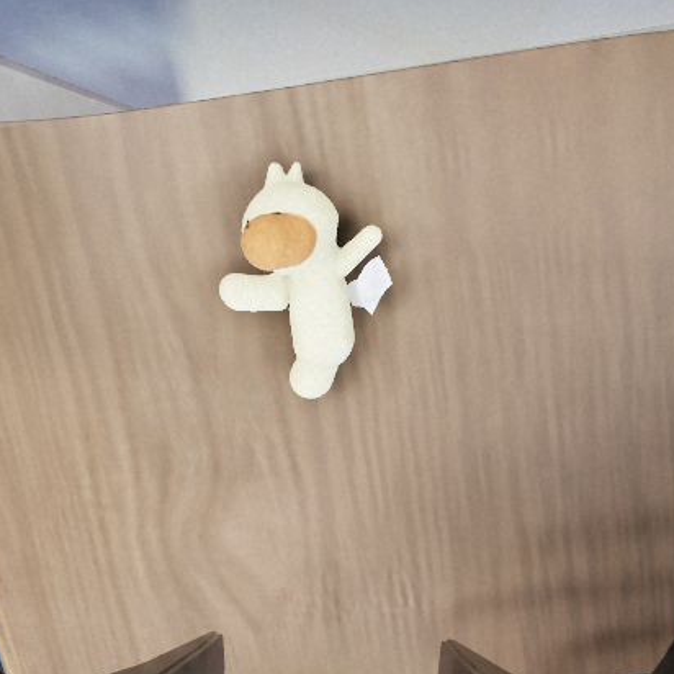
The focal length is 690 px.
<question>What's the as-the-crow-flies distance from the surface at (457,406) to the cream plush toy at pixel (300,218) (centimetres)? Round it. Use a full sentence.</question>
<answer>The segment joining the surface at (457,406) and the cream plush toy at pixel (300,218) has a length of 10 centimetres.</answer>
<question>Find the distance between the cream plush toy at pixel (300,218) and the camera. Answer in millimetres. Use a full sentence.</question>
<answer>The estimated depth of the cream plush toy at pixel (300,218) from the camera is 208 millimetres.</answer>
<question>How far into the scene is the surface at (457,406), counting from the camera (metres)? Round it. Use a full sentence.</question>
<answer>From the lens, the surface at (457,406) is about 0.26 metres away.</answer>
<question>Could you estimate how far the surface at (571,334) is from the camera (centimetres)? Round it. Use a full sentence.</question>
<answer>The range from the camera to the surface at (571,334) is 25 centimetres.</answer>
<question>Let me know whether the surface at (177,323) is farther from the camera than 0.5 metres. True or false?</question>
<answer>False.</answer>
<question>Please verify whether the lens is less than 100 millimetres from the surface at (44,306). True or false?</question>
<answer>False.</answer>
